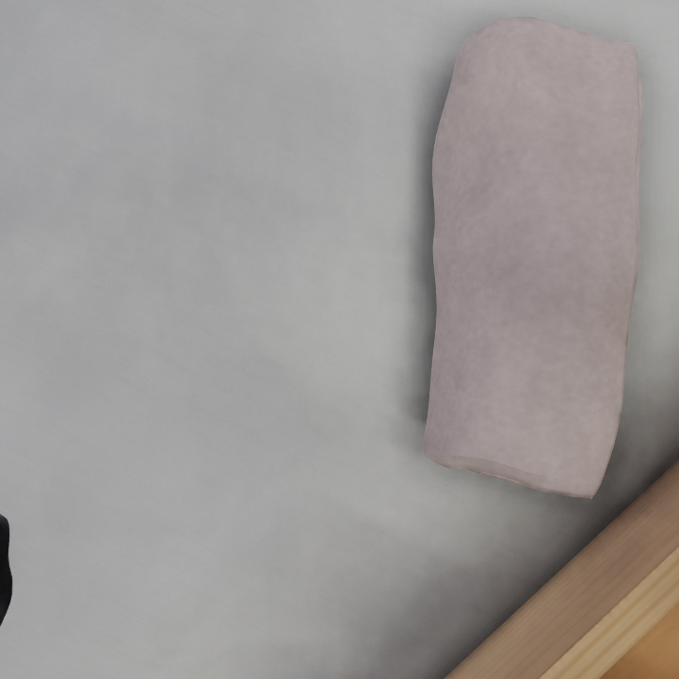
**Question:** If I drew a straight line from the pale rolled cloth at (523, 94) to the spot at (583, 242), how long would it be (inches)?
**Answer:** 1.4

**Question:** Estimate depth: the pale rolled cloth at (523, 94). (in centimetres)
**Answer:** 17.3

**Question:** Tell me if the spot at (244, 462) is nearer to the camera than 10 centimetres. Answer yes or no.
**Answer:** no

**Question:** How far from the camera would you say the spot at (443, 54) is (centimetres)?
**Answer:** 20.8

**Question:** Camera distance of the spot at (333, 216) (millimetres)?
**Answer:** 209

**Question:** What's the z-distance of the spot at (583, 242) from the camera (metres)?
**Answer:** 0.164

